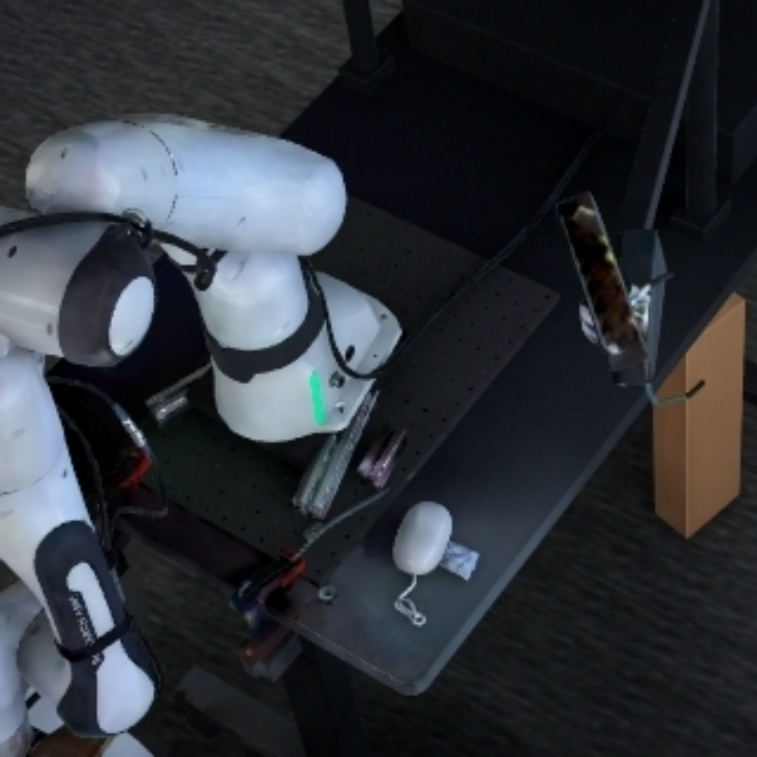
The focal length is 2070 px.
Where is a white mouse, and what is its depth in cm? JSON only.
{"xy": [431, 531], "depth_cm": 216.3}
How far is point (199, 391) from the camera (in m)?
2.273
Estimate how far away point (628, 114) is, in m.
2.477
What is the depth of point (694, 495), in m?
3.149
